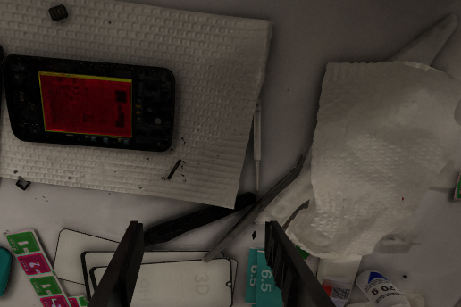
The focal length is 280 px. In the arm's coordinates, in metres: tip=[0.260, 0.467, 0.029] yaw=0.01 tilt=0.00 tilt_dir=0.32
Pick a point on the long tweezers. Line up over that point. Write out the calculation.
Long tweezers: at (261, 202)
Spot straight below the gripper: (198, 174)
Offset right in the image ≈ 0.061 m
Offset up in the image ≈ -0.028 m
Image right, in the arm's axes = (cos(yaw), sin(yaw)) = (cos(0.01), sin(0.01)) = (1.000, 0.010)
Image up, in the arm's axes = (-sin(yaw), cos(yaw)) = (-0.010, 1.000)
Move = offset right · image right + offset up · image up = 0.061 · (1.000, 0.010) + (-0.028) · (-0.010, 1.000) = (0.061, -0.027) m
New position = tip + move = (0.260, 0.467) + (0.061, -0.027) = (0.321, 0.440) m
Length of the move = √(0.061² + (-0.027)²) = 0.067 m
Lined up already (within 0.02 m)? 0.067 ≥ 0.02, so no
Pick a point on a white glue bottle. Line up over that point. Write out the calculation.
White glue bottle: at (368, 285)
Spot straight below the gripper: (198, 174)
Offset right in the image ≈ 0.182 m
Offset up in the image ≈ -0.120 m
Image right, in the arm's axes = (cos(yaw), sin(yaw)) = (cos(0.01), sin(0.01)) = (1.000, 0.010)
Image up, in the arm's axes = (-sin(yaw), cos(yaw)) = (-0.010, 1.000)
Move = offset right · image right + offset up · image up = 0.182 · (1.000, 0.010) + (-0.120) · (-0.010, 1.000) = (0.183, -0.118) m
New position = tip + move = (0.260, 0.467) + (0.183, -0.118) = (0.443, 0.349) m
Length of the move = √(0.183² + (-0.118)²) = 0.218 m
Lined up already (within 0.02 m)? 0.218 ≥ 0.02, so no
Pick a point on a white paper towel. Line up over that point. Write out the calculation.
White paper towel: at (398, 144)
Spot straight below the gripper: (198, 174)
Offset right in the image ≈ 0.177 m
Offset up in the image ≈ 0.031 m
Image right, in the arm's axes = (cos(yaw), sin(yaw)) = (cos(0.01), sin(0.01)) = (1.000, 0.010)
Image up, in the arm's axes = (-sin(yaw), cos(yaw)) = (-0.010, 1.000)
Move = offset right · image right + offset up · image up = 0.177 · (1.000, 0.010) + 0.031 · (-0.010, 1.000) = (0.177, 0.033) m
New position = tip + move = (0.260, 0.467) + (0.177, 0.033) = (0.437, 0.500) m
Length of the move = √(0.177² + 0.033²) = 0.180 m
Lined up already (within 0.02 m)? 0.180 ≥ 0.02, so no
